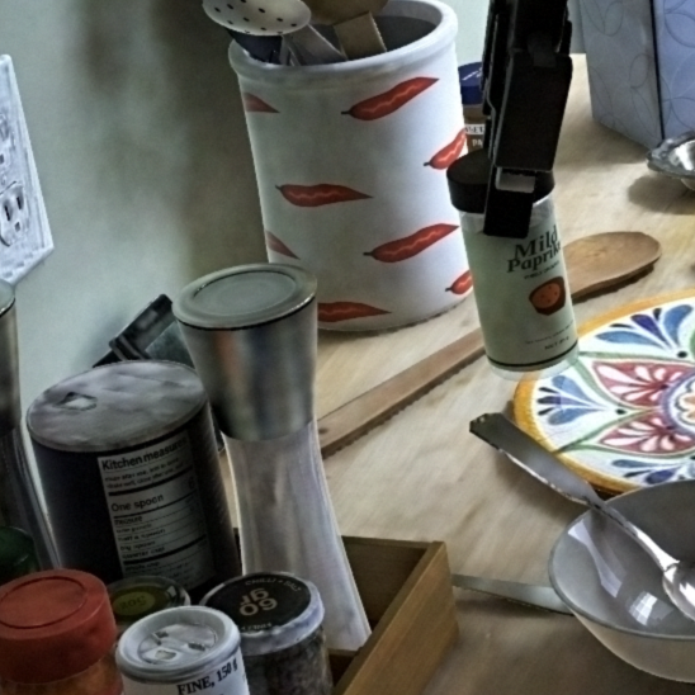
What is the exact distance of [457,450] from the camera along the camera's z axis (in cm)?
129.8

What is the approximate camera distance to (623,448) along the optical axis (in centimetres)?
124.8

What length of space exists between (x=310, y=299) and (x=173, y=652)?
0.177 metres

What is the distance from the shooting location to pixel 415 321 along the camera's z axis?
1462 millimetres

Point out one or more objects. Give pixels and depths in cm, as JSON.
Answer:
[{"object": "wooden spoon", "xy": [425, 376], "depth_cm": 136.9}]

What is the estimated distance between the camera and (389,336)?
4.748ft

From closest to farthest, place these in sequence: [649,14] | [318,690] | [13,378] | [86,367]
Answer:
[318,690], [13,378], [86,367], [649,14]

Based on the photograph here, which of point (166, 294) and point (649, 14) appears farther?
point (649, 14)

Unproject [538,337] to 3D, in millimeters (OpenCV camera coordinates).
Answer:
(94, -5, 1144)

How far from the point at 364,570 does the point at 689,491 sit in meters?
0.161

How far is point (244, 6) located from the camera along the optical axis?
1306 mm

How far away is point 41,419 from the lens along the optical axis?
3.506 ft

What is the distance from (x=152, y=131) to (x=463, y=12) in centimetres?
51.5

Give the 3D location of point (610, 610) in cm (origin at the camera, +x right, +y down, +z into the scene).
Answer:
(12.3, 12.3, 109.0)

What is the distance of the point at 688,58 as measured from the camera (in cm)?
162.4

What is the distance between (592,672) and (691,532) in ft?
0.295

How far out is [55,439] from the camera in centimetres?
104.7

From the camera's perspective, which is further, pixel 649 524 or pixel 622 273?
pixel 622 273
